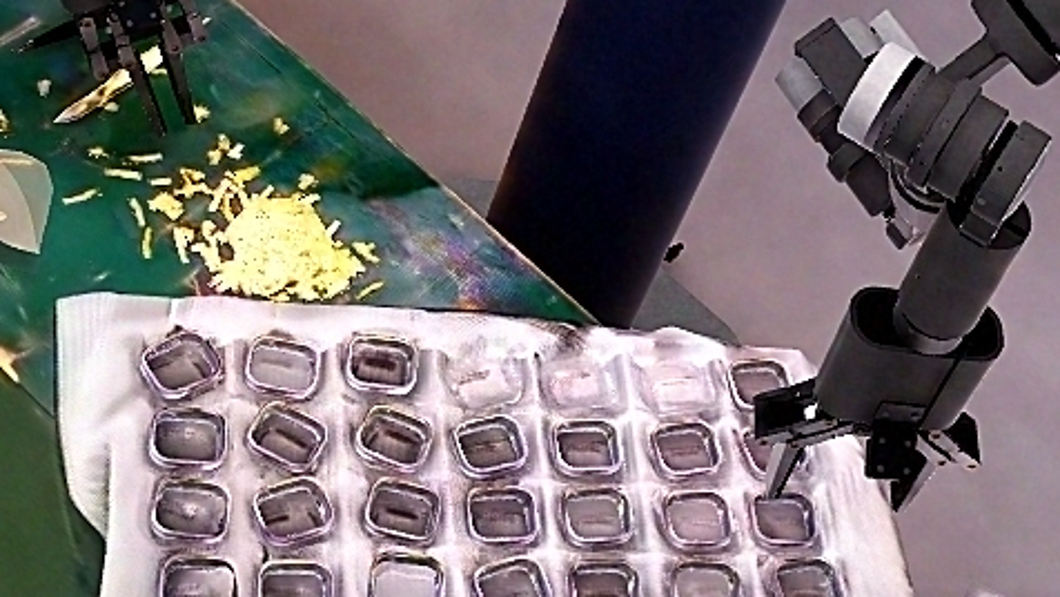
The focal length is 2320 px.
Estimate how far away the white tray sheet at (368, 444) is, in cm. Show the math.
Real size ≈ 55.9 cm
Endpoints: (60, 444), (859, 444)
Size in pixels = 859 - 60 = 799 px
Depth = focal length * real size / size in pixels = 2320 * 55.9 / 799 = 162.3 cm
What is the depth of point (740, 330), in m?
2.677
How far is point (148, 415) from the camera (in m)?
1.530
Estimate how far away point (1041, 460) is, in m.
2.685
